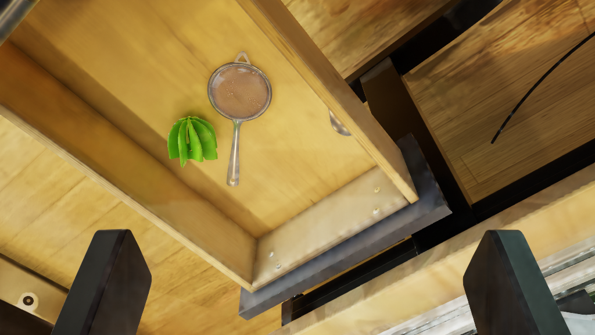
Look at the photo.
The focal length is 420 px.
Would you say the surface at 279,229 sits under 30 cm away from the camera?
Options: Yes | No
No
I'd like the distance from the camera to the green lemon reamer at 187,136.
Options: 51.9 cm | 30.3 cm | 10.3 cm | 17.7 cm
51.9 cm
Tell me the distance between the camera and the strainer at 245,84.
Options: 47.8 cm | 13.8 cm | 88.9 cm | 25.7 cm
47.8 cm
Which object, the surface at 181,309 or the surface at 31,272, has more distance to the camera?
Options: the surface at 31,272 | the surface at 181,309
the surface at 181,309
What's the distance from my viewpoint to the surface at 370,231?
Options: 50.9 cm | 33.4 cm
50.9 cm
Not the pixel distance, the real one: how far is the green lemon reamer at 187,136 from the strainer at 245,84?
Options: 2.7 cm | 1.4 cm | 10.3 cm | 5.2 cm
10.3 cm
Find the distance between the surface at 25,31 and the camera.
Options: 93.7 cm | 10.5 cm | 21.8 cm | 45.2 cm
45.2 cm
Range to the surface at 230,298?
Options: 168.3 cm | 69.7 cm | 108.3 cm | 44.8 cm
168.3 cm
